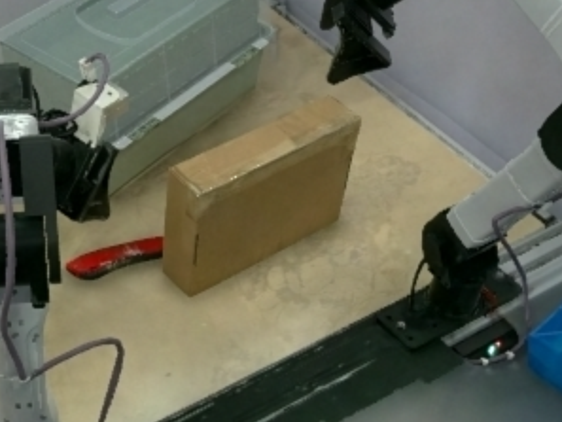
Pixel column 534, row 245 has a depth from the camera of 4.8 ft.
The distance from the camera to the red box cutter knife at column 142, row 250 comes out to 4.3 ft.
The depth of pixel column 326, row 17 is 4.1 ft.
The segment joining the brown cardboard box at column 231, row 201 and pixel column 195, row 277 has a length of 0.4 ft.
